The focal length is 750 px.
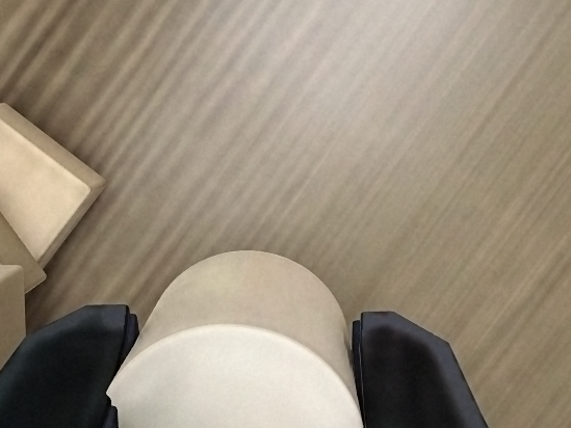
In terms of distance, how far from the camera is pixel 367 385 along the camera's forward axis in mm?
83

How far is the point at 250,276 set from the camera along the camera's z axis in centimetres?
9.4

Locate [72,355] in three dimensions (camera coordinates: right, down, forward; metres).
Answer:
(-0.023, 0.016, 0.084)

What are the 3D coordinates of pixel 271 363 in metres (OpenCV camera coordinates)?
(-0.001, 0.015, 0.078)

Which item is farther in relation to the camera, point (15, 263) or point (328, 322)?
point (15, 263)

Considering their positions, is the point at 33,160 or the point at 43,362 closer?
the point at 43,362

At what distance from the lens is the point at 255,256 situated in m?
0.103

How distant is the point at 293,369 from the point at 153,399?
0.015 meters

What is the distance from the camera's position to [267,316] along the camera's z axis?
81 mm

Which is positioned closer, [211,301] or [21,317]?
[211,301]

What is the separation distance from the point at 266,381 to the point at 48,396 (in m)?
0.023

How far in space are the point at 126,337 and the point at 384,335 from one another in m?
0.030

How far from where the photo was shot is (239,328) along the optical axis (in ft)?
0.253

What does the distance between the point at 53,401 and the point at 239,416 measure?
0.019 m

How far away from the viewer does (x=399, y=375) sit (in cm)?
8.4

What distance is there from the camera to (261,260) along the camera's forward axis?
10.1 centimetres

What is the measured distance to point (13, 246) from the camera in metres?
0.156
